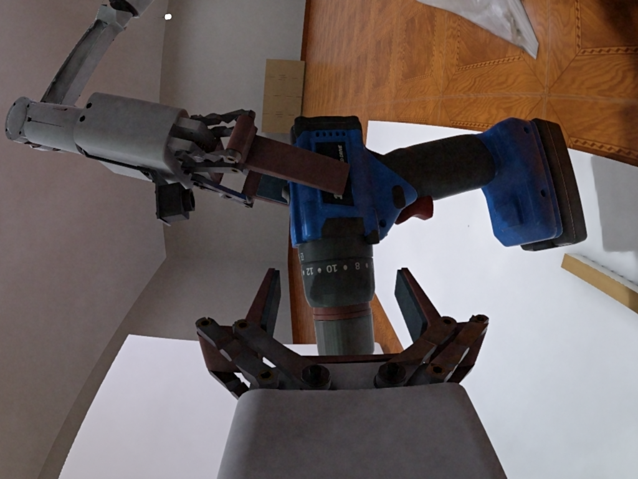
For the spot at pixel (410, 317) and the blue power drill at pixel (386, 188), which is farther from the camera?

blue power drill at pixel (386, 188)

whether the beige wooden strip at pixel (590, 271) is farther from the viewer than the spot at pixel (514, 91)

no

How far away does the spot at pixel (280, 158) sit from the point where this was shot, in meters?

0.188

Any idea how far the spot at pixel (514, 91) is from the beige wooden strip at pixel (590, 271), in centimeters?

37.4

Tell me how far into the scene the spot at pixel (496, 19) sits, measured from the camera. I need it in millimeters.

458

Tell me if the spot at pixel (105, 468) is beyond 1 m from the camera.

no

